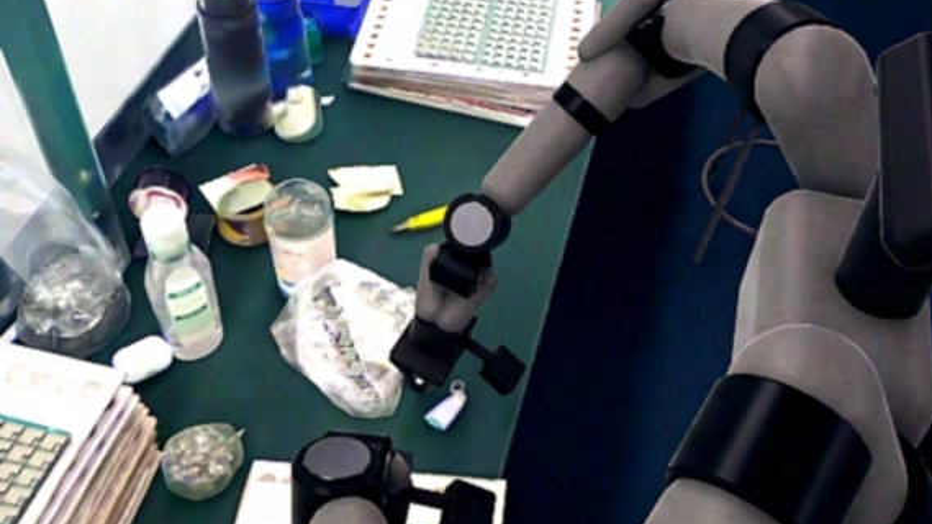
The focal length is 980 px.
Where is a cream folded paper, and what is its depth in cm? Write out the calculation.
Location: (356, 197)
Edges: (331, 190), (401, 187)
Apparent size = sqrt((401 - 331)^2 + (190 - 187)^2) = 70 px
Real size ≈ 10.3 cm
Depth = focal length * real size / apparent size = 980 * 10.3 / 70 = 144.2 cm
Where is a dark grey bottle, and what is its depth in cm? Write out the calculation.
Location: (235, 72)
Edges: (208, 70), (266, 59)
Apparent size = sqrt((266 - 208)^2 + (70 - 59)^2) = 59 px
Real size ≈ 8.6 cm
Depth = focal length * real size / apparent size = 980 * 8.6 / 59 = 142.8 cm
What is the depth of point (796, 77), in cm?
68.9
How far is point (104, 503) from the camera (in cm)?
101.0
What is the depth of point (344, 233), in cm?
138.0
